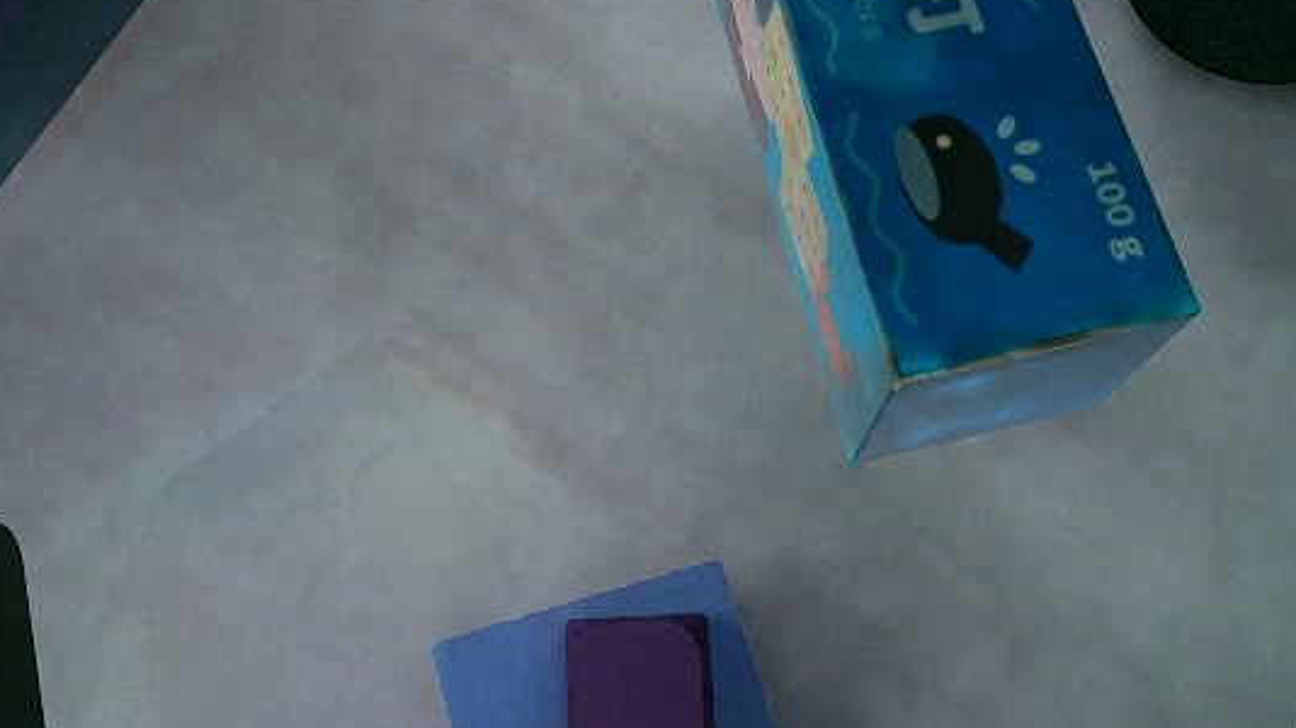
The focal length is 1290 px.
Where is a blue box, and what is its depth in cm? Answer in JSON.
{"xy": [986, 263], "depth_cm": 20.6}
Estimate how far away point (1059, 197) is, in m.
0.21
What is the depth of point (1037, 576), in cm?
35.3
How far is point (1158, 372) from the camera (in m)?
0.37
